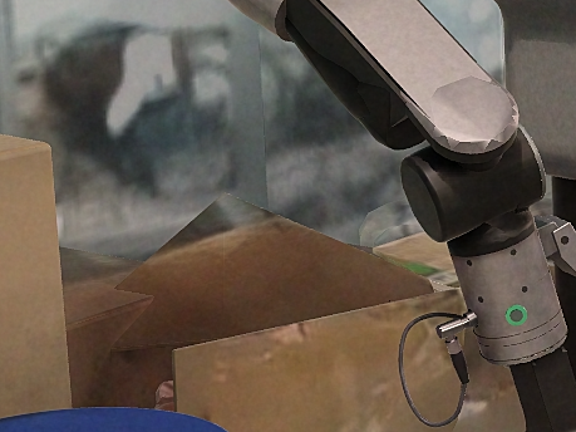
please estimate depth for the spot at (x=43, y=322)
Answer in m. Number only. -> 2.89
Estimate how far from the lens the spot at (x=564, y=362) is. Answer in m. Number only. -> 1.63
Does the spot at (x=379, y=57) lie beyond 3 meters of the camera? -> no
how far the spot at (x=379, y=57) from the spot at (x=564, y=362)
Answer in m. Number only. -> 0.23
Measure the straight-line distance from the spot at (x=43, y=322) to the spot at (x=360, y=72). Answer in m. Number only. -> 1.33
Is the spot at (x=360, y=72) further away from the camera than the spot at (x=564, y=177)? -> no
